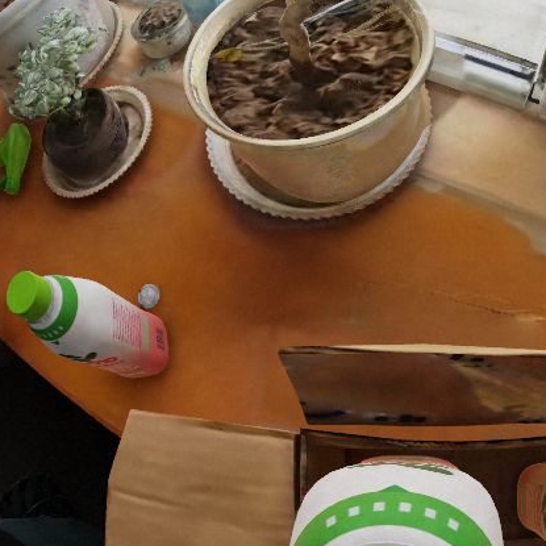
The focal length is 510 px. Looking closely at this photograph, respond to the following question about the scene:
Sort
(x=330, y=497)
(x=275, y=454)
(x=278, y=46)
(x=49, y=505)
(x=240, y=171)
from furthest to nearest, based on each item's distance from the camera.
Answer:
(x=49, y=505) > (x=240, y=171) > (x=278, y=46) > (x=275, y=454) > (x=330, y=497)

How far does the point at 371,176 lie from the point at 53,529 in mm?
774

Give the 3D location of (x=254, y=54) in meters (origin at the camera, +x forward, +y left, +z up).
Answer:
(0.434, 0.024, 0.194)

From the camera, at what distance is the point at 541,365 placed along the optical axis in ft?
0.506

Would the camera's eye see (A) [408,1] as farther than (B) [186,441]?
Yes

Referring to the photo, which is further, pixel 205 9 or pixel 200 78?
pixel 205 9

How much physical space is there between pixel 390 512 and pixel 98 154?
53.7 centimetres

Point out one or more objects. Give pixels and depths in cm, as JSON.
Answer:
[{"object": "potted tree", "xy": [319, 84], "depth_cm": 40.2}, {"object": "succulent", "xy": [92, 142], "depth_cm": 53.7}]

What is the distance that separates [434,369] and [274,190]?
36.6cm

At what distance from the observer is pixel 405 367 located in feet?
0.581

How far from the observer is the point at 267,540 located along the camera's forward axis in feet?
0.752

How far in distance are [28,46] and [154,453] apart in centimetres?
47.7

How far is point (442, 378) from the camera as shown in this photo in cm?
18.1

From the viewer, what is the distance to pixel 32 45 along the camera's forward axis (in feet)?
1.677

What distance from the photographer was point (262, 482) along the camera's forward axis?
23.8cm

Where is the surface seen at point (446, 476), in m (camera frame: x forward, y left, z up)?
(0.122, -0.043, -0.055)

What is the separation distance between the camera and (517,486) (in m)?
0.358

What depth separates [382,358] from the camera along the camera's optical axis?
6.69 inches
